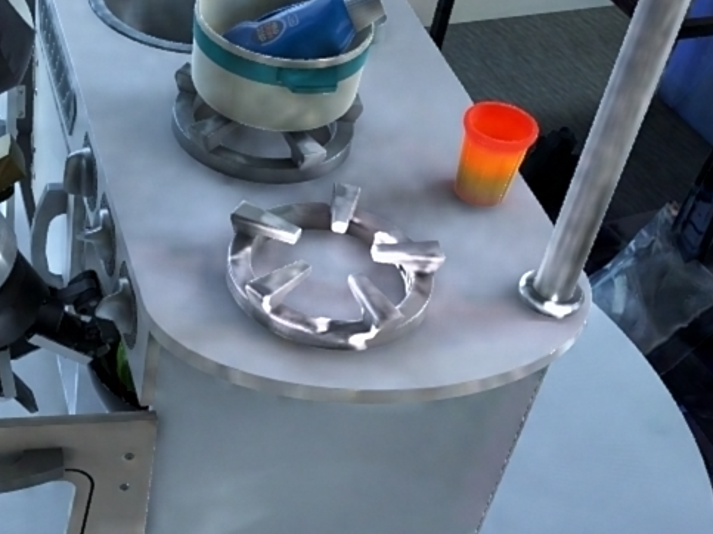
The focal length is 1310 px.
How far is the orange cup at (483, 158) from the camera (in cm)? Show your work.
Real span ≈ 7.1 cm
Edge pixels: (463, 199), (510, 105)
Span in pixels = sqrt((510 - 463)^2 + (199 - 105)^2) = 105 px
Depth = focal length * real span / span in pixels = 1310 * 7.1 / 105 = 88.6 cm
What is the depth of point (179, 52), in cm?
101.5
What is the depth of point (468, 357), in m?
0.801
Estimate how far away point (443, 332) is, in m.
0.815
